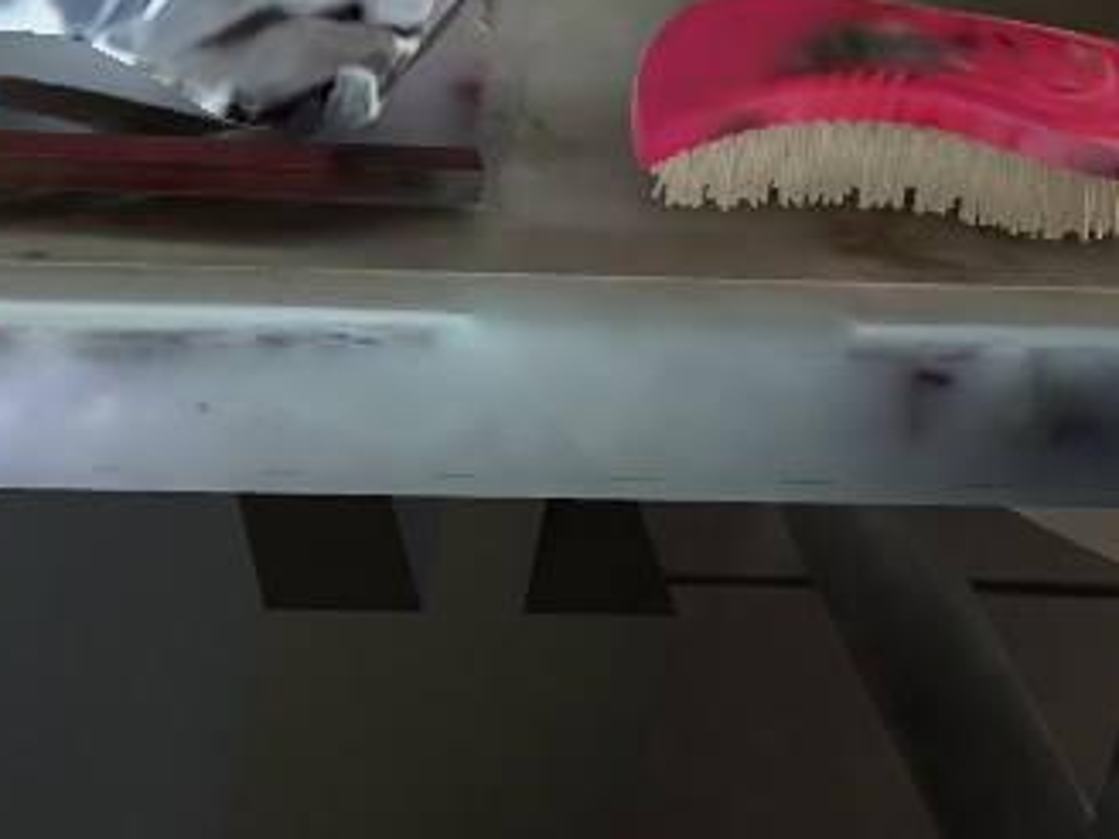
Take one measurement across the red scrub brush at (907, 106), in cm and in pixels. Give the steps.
Actual size ≈ 4.2 cm
Edges: (899, 207), (917, 3)
Size in the image = √((917 - 899)² + (207 - 3)²) = 205 px
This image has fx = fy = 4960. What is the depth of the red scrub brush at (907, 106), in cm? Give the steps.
Depth = focal length · actual size / size in the image = 4960 · 4.2 / 205 = 101.6 cm
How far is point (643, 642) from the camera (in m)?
1.180
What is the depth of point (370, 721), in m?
1.183
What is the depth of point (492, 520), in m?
1.155
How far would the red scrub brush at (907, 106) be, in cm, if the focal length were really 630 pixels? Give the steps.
Depth = focal length · actual size / size in the image = 630 · 4.2 / 205 = 12.9 cm
